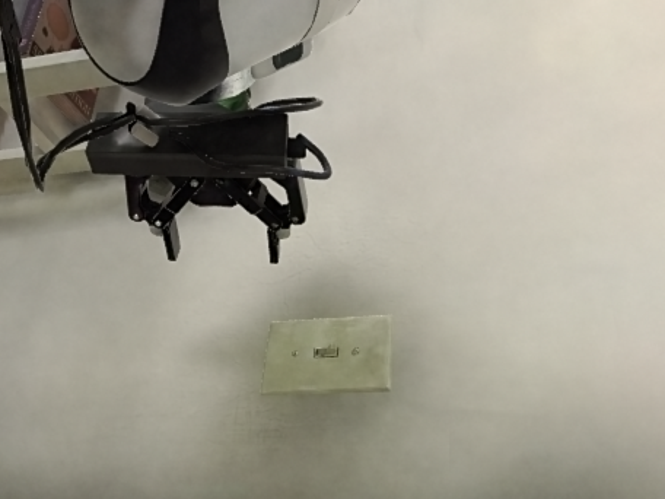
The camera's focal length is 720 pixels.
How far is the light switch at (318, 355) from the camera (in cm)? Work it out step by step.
Actual size ≈ 12.4 cm
Opposite edges: (265, 357), (391, 353)
Apparent size = √((391 − 265)² + (357 − 353)²) = 126 px
Distance = focal length × actual size / apparent size = 720 × 12.4 / 126 = 70.9 cm
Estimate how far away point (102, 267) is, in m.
0.843
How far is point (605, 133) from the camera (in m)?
0.738
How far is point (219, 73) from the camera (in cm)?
37.7
